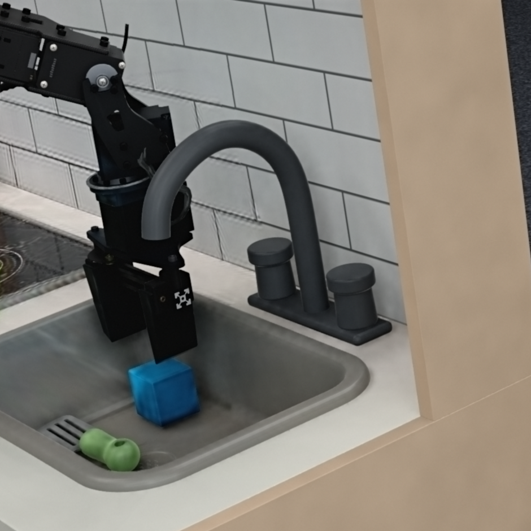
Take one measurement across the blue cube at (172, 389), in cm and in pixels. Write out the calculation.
True size ≈ 4.1 cm
Endpoints: (133, 398), (195, 385)
Size in the image = √((195 − 133)² + (398 − 385)²) = 63 px
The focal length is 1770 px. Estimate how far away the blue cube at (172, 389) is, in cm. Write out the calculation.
Depth = focal length × true size ÷ size in the image = 1770 × 4.1 ÷ 63 = 115.2 cm
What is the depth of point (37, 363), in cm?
110.2
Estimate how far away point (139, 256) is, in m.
1.043
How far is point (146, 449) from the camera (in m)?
1.061
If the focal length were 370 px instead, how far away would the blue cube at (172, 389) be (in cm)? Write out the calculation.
Depth = focal length × true size ÷ size in the image = 370 × 4.1 ÷ 63 = 24.1 cm
